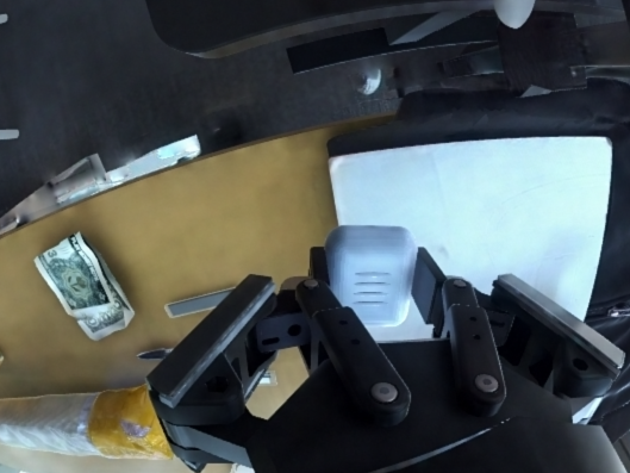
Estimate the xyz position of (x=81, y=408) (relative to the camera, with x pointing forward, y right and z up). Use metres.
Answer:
(0.258, -0.226, -0.163)

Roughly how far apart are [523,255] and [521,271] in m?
0.012

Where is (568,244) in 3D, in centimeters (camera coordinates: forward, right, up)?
(20.8, 18.3, -0.2)

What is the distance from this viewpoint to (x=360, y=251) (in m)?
0.150

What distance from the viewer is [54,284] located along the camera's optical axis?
9.14 inches

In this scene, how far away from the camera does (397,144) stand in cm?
20.2

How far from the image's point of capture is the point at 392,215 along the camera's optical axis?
206 mm

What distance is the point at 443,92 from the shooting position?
16.5 cm

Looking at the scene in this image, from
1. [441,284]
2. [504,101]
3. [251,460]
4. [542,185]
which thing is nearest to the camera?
[251,460]

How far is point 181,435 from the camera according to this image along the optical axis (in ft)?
0.238

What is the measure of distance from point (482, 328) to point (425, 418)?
3.5cm

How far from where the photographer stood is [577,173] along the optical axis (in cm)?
18.8

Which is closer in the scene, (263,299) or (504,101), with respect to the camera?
(263,299)

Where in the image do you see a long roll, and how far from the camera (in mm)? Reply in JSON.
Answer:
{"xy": [129, 434], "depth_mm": 235}

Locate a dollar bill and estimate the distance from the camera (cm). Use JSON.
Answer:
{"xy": [99, 310], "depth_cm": 24.4}

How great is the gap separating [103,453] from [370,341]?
0.333m

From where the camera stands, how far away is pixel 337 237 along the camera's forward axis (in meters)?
0.152

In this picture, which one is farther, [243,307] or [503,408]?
[243,307]

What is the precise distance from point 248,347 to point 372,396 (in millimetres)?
64
